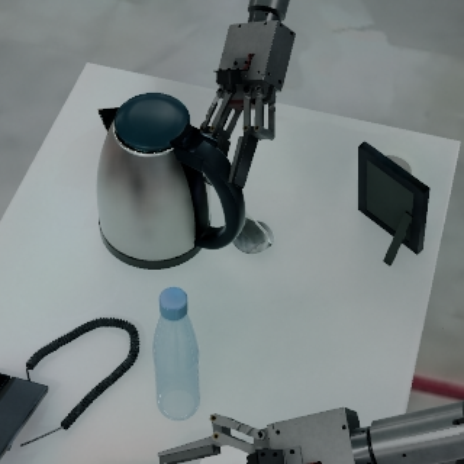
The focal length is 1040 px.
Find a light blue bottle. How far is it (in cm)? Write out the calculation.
Pixel: (168, 360)
Endpoints: (154, 366), (200, 366)
Size in pixels = 200 - 154 = 46 px
Actual size ≈ 5.3 cm
Depth = focal length × actual size / size in pixels = 1040 × 5.3 / 46 = 119.8 cm
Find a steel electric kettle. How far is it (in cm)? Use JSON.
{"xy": [155, 137], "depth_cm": 127.4}
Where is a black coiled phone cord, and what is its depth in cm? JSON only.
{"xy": [58, 344], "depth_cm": 132.9}
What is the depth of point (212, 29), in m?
2.891
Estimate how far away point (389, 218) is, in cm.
143.4
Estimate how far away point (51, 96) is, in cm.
271.7
